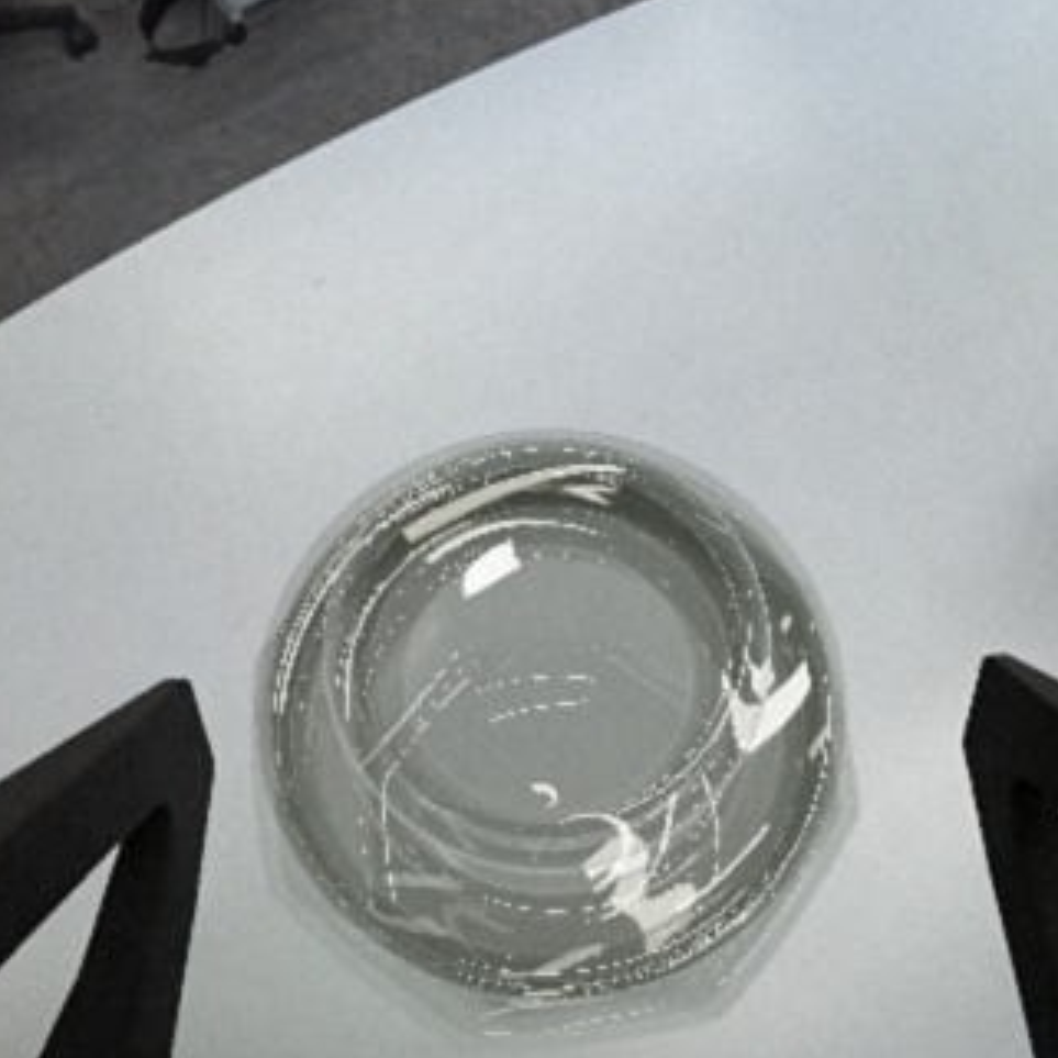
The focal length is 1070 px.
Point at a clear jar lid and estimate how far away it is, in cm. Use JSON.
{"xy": [644, 634], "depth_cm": 13.9}
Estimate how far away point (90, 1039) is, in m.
0.09
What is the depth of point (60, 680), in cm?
30.8
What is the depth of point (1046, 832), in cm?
10.2
